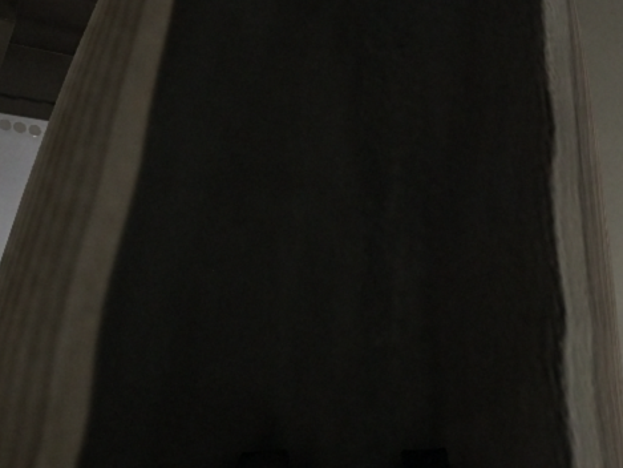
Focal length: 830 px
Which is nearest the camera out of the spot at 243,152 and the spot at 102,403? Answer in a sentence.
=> In the comparison between the spot at 243,152 and the spot at 102,403, the closer to the camera is the spot at 102,403.
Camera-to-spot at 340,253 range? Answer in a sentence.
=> From where the picture was taken, the spot at 340,253 is about 5 in away.
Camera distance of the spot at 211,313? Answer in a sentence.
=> Measured from the camera, the spot at 211,313 is 5 in away.
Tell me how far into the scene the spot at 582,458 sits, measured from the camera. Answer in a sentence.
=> Along the camera's viewing axis, the spot at 582,458 is 5 in out.
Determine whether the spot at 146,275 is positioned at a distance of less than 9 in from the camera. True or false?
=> true
